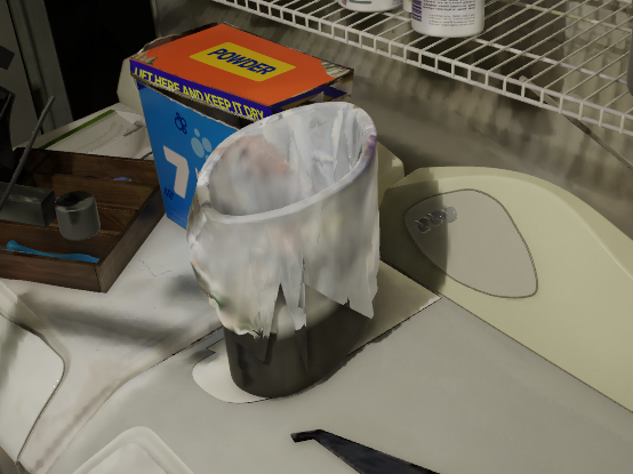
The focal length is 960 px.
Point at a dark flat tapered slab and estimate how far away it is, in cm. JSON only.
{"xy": [371, 467], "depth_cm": 106.9}
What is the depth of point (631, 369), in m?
1.105
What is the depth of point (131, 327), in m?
1.322
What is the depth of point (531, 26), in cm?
149.9
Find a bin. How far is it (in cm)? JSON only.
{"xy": [269, 264], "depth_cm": 104.7}
